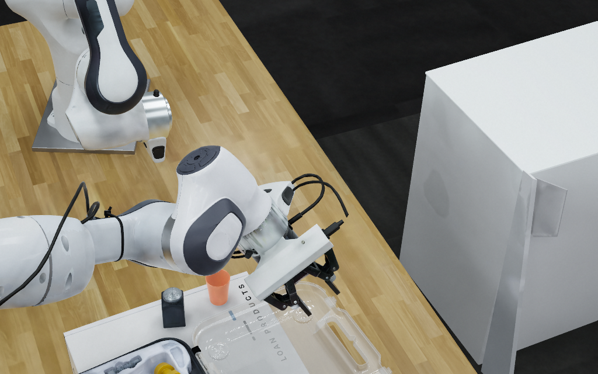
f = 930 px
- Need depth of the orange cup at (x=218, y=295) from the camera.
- ~151 cm
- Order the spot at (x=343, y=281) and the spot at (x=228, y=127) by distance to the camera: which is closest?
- the spot at (x=343, y=281)
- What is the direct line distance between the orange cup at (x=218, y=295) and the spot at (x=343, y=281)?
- ~31 cm
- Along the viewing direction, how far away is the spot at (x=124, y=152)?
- ~198 cm
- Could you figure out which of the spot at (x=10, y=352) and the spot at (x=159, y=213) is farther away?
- the spot at (x=10, y=352)
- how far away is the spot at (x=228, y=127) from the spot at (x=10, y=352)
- ~71 cm
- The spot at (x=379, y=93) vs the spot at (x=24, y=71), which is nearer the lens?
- the spot at (x=24, y=71)
